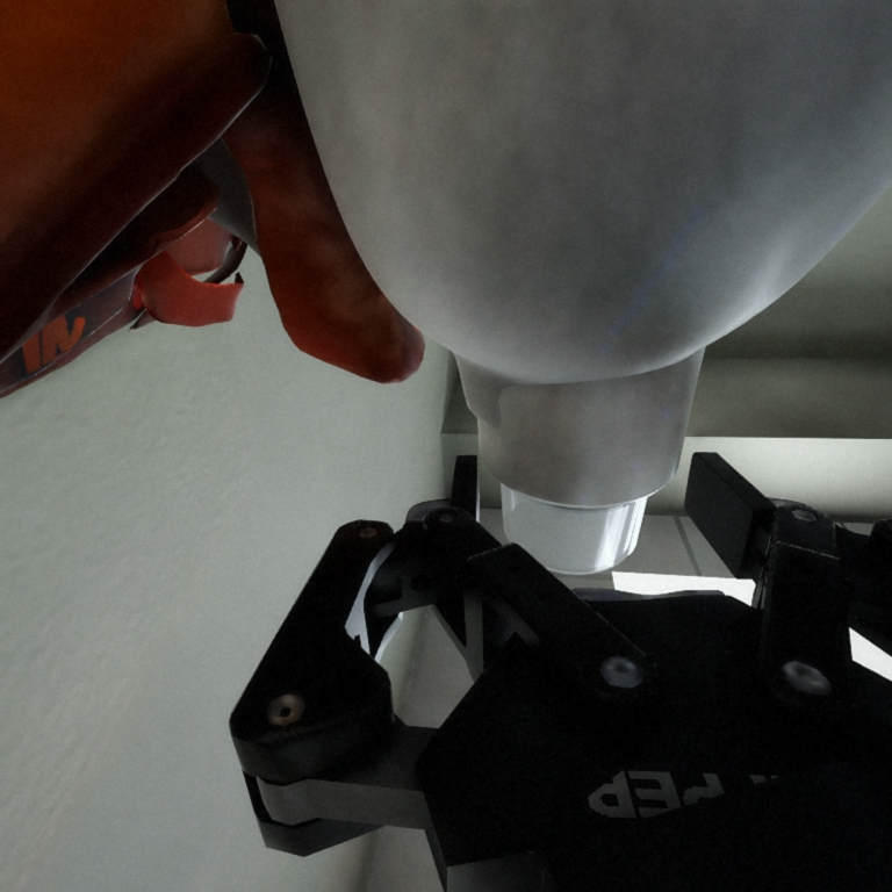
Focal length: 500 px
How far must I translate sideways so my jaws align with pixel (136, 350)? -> Left 33.6 centimetres
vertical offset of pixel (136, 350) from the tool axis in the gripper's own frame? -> Down 2.1 centimetres
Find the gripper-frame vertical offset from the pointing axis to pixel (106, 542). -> Down 16.1 centimetres
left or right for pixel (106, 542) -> Left
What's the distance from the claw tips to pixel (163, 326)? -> 44.9 centimetres
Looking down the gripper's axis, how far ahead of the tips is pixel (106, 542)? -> 17.0 centimetres
